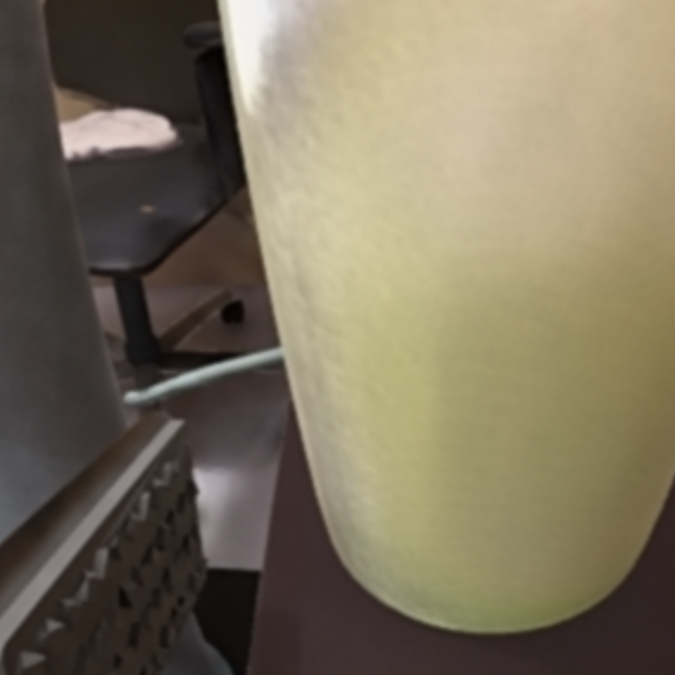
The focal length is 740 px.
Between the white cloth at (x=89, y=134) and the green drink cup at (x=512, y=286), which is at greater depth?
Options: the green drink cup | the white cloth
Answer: the white cloth
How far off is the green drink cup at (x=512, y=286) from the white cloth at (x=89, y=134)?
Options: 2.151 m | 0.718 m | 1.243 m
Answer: 1.243 m
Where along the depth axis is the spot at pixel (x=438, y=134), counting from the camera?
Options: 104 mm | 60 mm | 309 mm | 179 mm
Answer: 60 mm
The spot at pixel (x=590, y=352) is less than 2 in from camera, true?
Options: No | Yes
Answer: No
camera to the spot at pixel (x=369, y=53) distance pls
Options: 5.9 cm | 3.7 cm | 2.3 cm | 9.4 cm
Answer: 5.9 cm
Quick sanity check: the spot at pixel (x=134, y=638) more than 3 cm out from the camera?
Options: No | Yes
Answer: Yes
